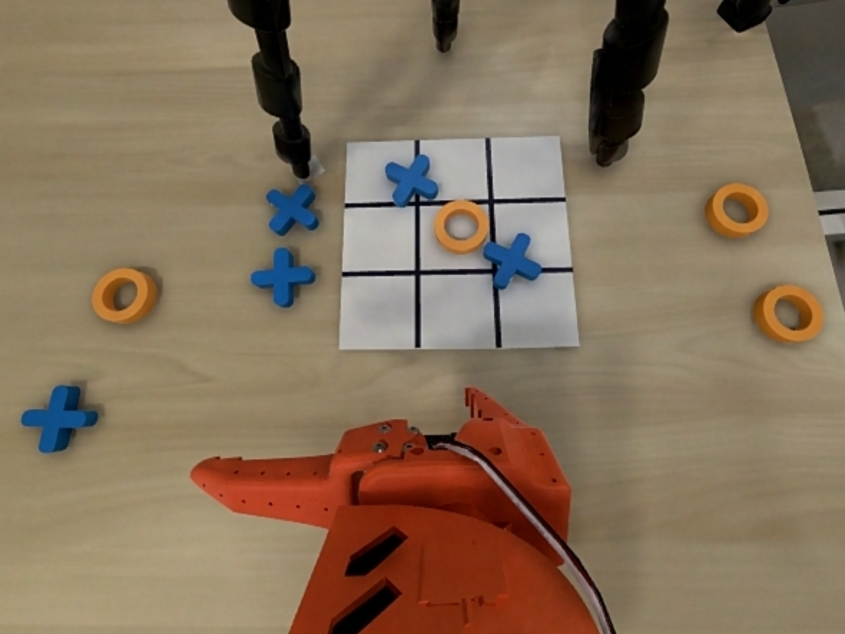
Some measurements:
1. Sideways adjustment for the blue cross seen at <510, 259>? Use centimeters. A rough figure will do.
5 centimeters right.
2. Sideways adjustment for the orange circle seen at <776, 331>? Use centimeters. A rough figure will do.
24 centimeters right.
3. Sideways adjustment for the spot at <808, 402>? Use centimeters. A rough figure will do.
26 centimeters right.
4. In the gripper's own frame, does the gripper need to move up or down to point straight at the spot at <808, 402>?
Down.
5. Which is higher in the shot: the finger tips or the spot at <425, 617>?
The finger tips.
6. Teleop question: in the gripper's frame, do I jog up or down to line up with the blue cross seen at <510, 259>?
Up.
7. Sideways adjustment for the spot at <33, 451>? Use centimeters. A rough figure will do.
30 centimeters left.
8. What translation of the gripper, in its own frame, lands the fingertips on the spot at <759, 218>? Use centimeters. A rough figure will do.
25 centimeters right; 10 centimeters up; 9 centimeters forward.
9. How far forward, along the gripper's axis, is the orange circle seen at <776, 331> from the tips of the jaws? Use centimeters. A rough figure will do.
5 centimeters.
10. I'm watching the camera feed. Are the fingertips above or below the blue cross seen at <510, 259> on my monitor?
Below.
